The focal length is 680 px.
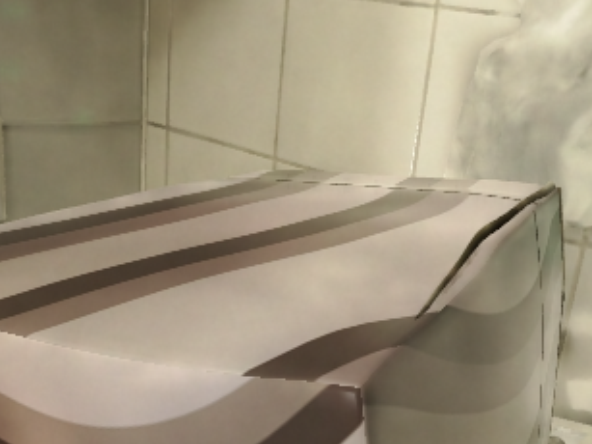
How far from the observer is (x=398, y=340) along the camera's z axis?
8.9 cm

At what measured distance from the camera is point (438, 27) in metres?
0.378

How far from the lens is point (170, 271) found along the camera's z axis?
0.392 ft

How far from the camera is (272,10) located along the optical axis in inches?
17.99

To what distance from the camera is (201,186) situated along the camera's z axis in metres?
0.194

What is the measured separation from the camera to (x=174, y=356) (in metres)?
0.093

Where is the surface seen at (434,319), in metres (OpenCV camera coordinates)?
(0.021, 0.015, 0.099)

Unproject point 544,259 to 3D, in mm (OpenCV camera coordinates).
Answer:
(63, 9, 162)

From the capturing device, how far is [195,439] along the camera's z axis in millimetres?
91

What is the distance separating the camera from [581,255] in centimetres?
34.1

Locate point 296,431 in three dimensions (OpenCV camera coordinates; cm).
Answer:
(0.0, 2.6, 8.3)

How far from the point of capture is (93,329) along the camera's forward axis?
10.3 cm
